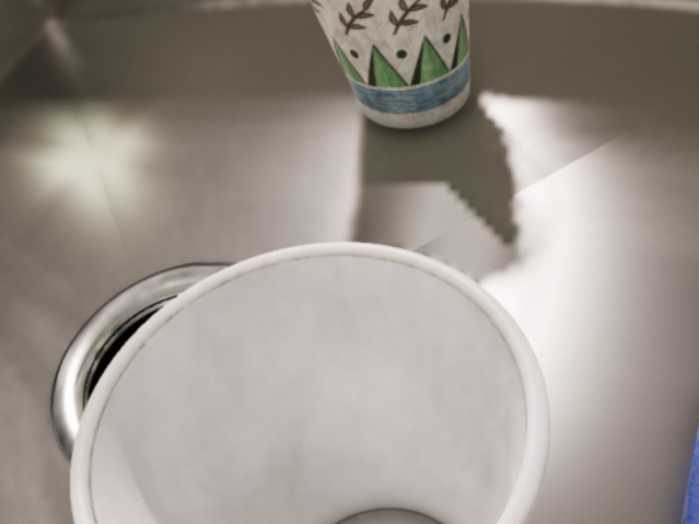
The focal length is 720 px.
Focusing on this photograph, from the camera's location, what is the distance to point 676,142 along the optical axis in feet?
1.011

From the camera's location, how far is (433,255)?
0.979 feet

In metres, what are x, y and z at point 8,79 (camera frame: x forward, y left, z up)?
(0.497, 0.258, 0.143)

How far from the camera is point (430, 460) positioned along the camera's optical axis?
0.192 m

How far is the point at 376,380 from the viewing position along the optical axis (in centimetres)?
17.8

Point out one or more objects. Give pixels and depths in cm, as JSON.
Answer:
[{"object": "paper cup", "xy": [265, 410], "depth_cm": 17.9}]

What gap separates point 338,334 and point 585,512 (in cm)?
10.9

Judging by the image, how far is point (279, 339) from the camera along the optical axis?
0.552 feet

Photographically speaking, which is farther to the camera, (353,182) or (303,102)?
(303,102)

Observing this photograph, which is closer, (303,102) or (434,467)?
(434,467)

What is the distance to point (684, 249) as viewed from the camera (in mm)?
269

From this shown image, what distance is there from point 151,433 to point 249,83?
0.971 ft

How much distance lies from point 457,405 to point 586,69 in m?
0.252

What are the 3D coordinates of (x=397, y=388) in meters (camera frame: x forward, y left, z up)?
(0.177, -0.012, -0.031)

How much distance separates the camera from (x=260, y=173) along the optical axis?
35.6 cm

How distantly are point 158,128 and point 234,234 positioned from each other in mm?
111

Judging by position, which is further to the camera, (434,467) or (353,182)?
(353,182)

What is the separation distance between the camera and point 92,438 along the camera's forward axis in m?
0.133
